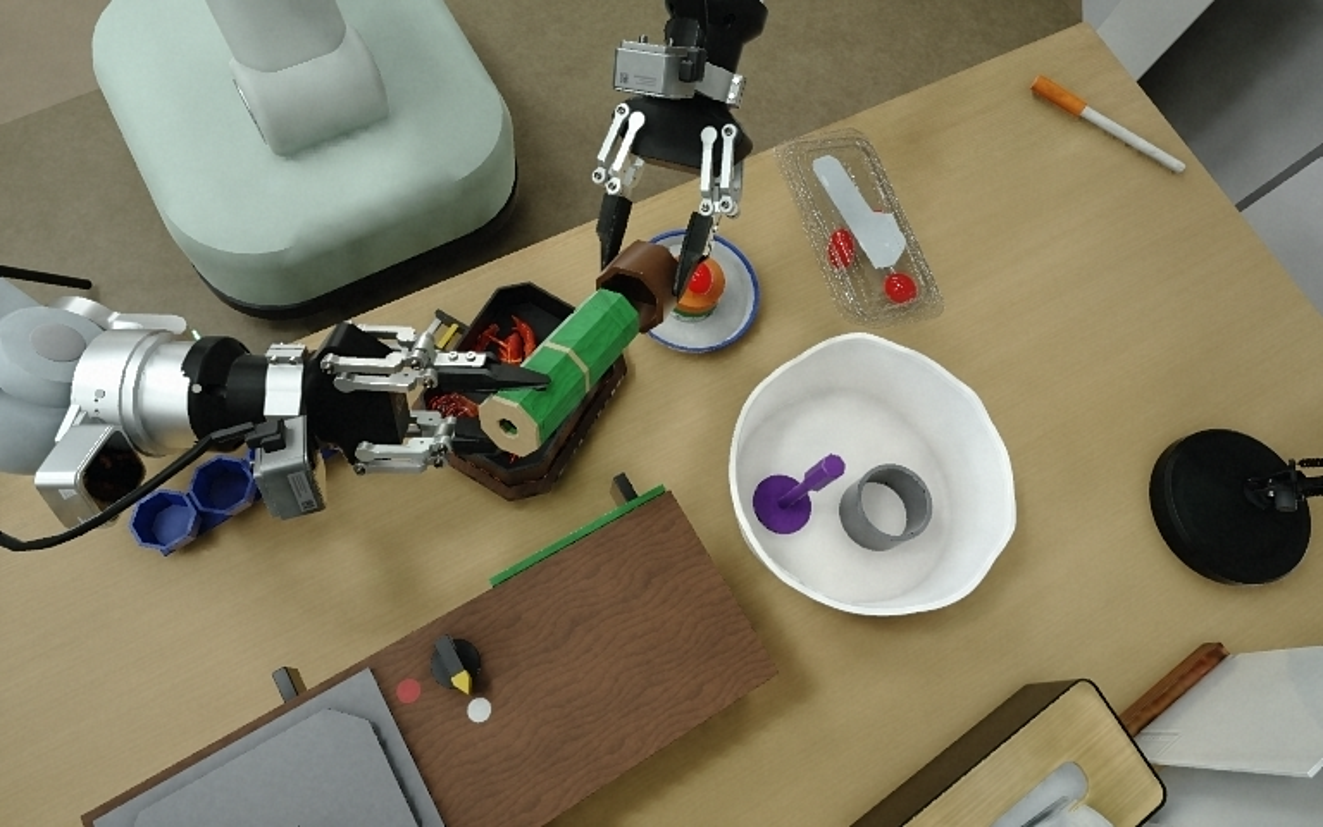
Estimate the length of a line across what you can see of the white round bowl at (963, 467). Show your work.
Actual size: about 23.0 cm
Opposite edges: (748, 398), (993, 561)
Apparent size = sqrt((993 - 748)^2 + (561 - 398)^2) = 294 px
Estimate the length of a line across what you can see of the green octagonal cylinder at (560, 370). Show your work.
Actual size: about 3.9 cm
Opposite edges: (537, 348), (585, 394)
Apparent size = sqrt((585 - 537)^2 + (394 - 348)^2) = 66 px
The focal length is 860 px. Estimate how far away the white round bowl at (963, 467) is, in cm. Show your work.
Distance from the camera = focal length * actual size / apparent size = 860 * 23.0 / 294 = 67.3 cm
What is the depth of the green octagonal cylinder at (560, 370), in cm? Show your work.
Distance from the camera = focal length * actual size / apparent size = 860 * 3.9 / 66 = 50.8 cm
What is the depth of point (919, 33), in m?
1.923
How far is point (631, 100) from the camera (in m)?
0.575
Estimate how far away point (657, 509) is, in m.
0.623
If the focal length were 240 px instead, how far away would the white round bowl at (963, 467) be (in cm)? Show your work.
Distance from the camera = focal length * actual size / apparent size = 240 * 23.0 / 294 = 18.8 cm
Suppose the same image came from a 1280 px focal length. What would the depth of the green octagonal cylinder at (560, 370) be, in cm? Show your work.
Distance from the camera = focal length * actual size / apparent size = 1280 * 3.9 / 66 = 75.6 cm
